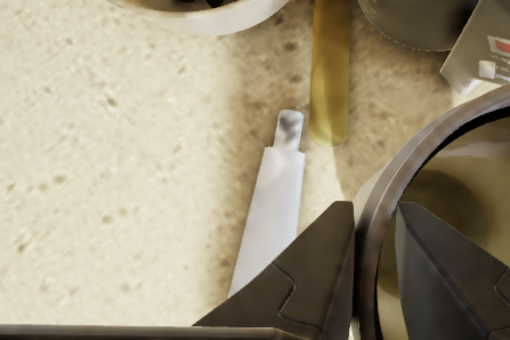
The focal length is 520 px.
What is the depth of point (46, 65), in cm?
34.7
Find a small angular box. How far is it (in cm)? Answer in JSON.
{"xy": [498, 41], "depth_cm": 24.6}
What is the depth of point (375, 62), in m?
0.343
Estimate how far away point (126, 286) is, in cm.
32.3
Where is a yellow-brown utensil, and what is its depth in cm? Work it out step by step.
Position in the image: (324, 56)
Opposite edges: (312, 44), (349, 45)
Size in pixels = sqrt((349 - 312)^2 + (45 - 44)^2) = 37 px
Real size ≈ 2.4 cm
Depth = focal length * real size / size in pixels = 520 * 2.4 / 37 = 33.7 cm
